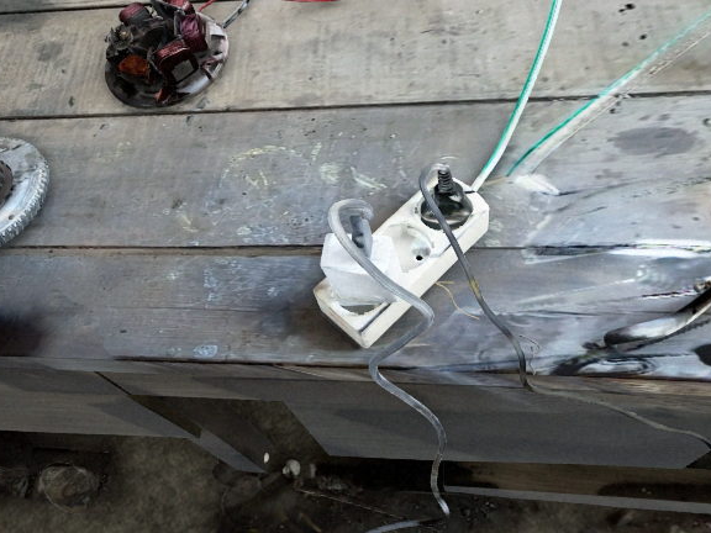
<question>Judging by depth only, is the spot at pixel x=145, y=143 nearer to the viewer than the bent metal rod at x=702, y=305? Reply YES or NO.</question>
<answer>NO.</answer>
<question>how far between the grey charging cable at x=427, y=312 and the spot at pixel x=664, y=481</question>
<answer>26.1 in.</answer>
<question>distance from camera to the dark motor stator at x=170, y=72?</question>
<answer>23.0 in.</answer>
